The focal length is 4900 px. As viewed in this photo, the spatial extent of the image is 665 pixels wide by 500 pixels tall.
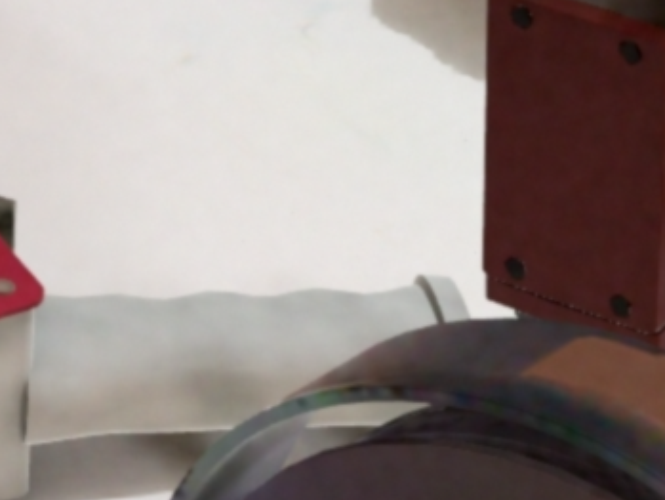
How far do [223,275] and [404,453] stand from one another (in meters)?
0.473

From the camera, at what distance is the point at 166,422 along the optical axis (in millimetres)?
1215

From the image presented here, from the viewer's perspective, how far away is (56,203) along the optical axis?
4.398 ft

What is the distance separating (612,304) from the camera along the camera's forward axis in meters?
0.997

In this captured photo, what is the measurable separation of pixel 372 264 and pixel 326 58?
4.47 inches

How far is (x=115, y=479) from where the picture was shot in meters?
1.226

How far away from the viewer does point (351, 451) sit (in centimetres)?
84.6

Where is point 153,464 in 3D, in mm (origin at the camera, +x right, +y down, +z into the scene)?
(-45, 54, 1232)

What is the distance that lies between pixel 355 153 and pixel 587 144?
1.263 feet

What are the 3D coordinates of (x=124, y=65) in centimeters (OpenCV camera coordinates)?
(-6.0, -5.3, 140.6)

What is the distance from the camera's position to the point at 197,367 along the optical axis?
121.0 centimetres

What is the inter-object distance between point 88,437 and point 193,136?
0.505 feet

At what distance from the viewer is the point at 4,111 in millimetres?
1383

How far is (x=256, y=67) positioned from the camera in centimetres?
140.6

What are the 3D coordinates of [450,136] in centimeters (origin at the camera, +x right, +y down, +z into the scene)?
(3.3, -3.2, 137.3)

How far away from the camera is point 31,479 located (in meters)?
1.226
